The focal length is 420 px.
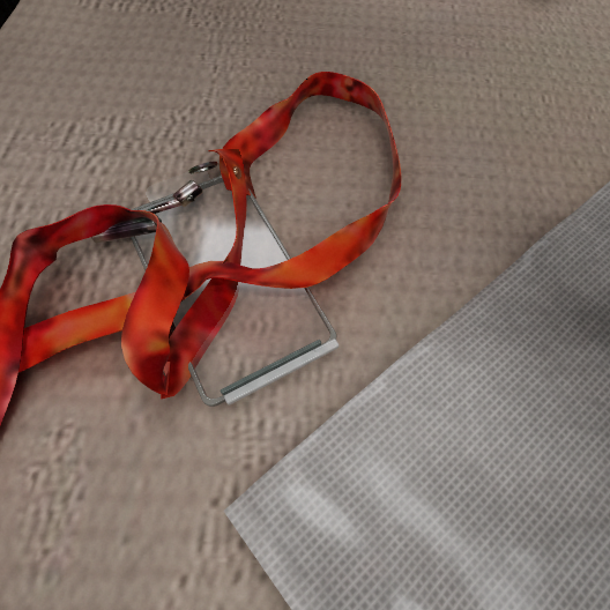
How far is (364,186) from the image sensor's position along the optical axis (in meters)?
0.208

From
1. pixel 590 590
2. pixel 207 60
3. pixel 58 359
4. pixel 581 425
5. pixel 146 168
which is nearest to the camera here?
pixel 590 590

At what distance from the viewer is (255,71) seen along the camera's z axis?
25.0cm

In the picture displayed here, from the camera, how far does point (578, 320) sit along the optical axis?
0.163 m

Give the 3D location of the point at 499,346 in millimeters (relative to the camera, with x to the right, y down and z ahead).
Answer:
(79, 17, 160)

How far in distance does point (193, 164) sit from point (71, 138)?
0.064 meters

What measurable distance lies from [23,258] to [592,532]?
225 mm

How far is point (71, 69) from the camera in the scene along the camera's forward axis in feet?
0.839

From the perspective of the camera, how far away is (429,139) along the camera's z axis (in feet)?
0.721

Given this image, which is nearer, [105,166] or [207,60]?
[105,166]

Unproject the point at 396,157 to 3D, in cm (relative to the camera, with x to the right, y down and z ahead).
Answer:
(4.4, -6.9, 19.7)

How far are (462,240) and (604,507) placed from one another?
0.120 meters

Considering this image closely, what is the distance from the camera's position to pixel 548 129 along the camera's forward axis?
0.218 metres

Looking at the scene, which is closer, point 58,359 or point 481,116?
point 58,359

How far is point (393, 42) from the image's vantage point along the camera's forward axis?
25.7 cm

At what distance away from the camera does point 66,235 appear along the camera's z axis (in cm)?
18.0

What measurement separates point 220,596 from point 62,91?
25.4cm
